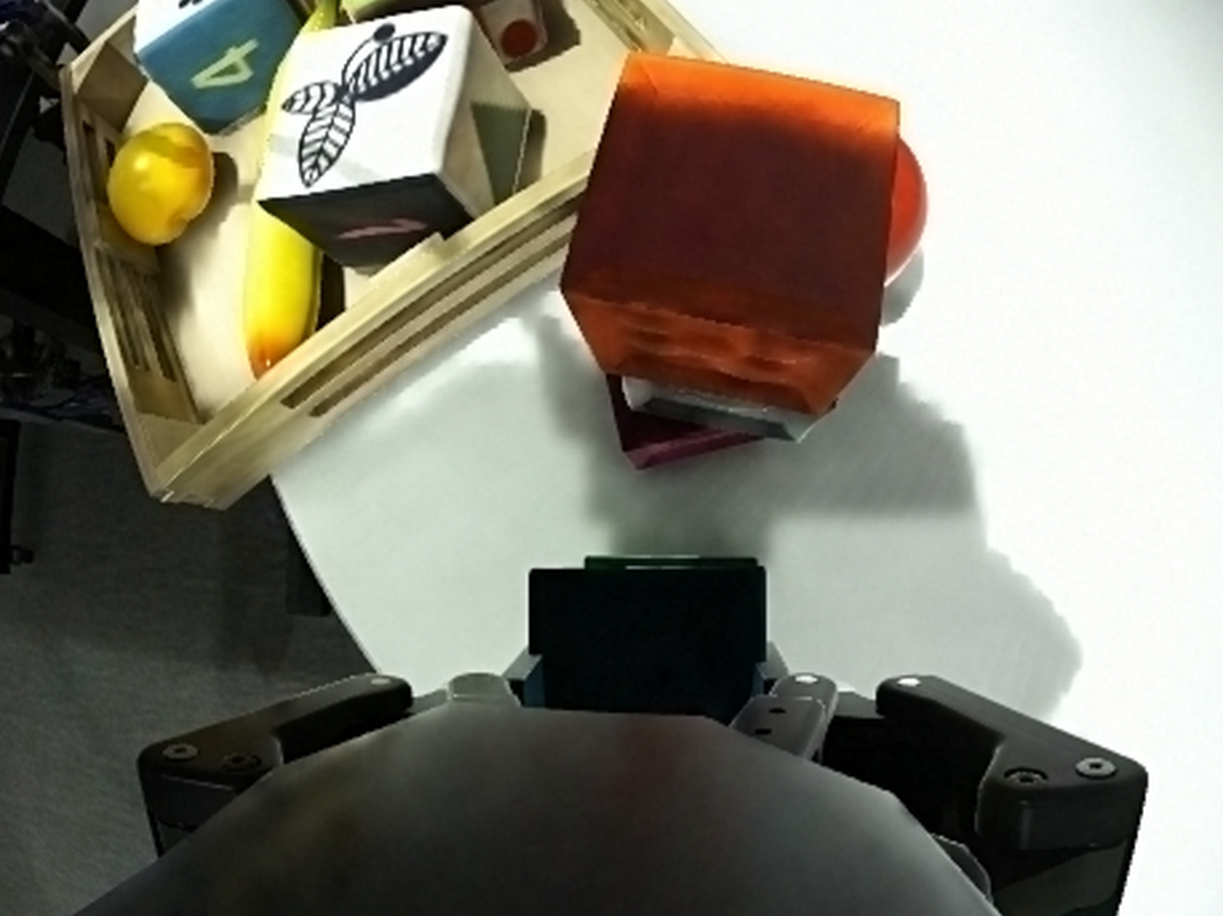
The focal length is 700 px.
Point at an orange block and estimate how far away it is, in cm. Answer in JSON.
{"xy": [794, 236], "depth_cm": 11.8}
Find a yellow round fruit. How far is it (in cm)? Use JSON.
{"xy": [150, 164], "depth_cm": 24.2}
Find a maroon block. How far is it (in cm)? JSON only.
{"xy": [647, 431], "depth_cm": 22.0}
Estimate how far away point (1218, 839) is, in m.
0.240
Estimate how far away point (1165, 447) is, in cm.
26.9
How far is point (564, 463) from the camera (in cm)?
27.3
